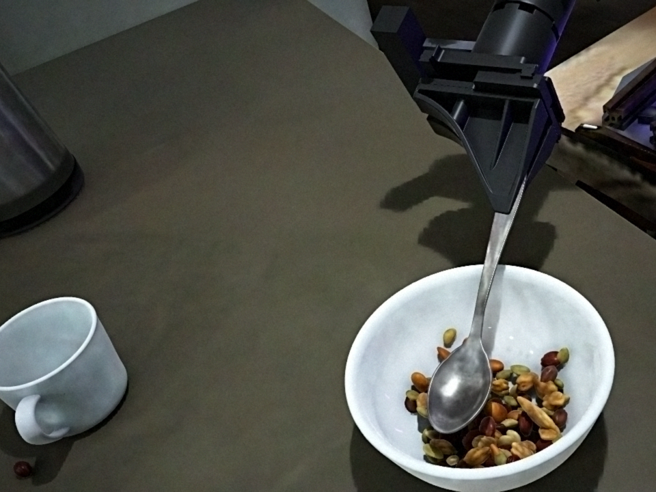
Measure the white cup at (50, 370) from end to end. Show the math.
Real size ≈ 10.6 cm
Endpoints: (20, 312), (82, 431)
Apparent size = √((82 − 20)² + (431 − 312)²) = 134 px
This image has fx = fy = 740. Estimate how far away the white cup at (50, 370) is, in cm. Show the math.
Depth = focal length × real size ÷ apparent size = 740 × 10.6 ÷ 134 = 58.5 cm
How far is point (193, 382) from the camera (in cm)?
58.4
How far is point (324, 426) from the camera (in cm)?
52.5
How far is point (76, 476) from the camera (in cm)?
53.8
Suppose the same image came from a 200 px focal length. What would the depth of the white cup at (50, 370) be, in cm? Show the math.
Depth = focal length × real size ÷ apparent size = 200 × 10.6 ÷ 134 = 15.8 cm
